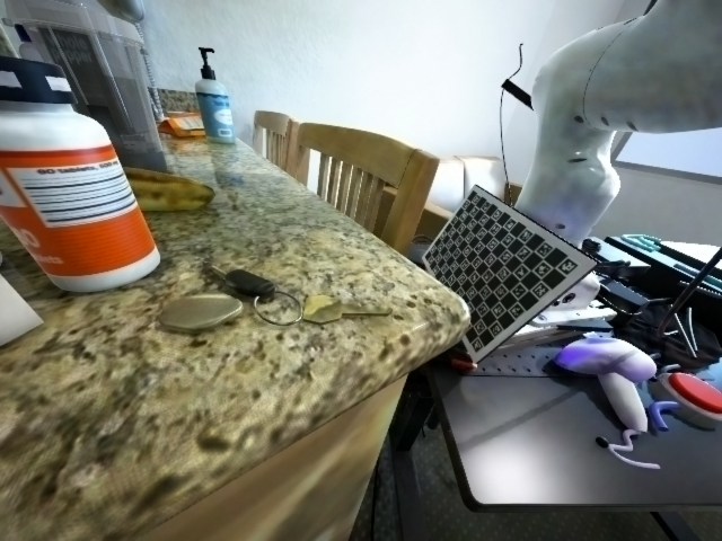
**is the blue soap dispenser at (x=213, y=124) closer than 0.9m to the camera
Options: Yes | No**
Yes

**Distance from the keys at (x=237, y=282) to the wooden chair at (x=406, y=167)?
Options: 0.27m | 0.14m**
0.27m

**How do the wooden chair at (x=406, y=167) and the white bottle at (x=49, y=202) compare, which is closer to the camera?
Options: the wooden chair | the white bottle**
the white bottle

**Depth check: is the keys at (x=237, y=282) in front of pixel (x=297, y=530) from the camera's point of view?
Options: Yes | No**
Yes

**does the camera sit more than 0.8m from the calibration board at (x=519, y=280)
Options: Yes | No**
No

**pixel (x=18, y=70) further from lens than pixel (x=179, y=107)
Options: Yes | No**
No

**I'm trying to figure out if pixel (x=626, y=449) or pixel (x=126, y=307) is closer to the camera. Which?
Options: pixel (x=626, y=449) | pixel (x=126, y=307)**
pixel (x=126, y=307)

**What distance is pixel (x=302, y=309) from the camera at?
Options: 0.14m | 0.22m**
0.14m

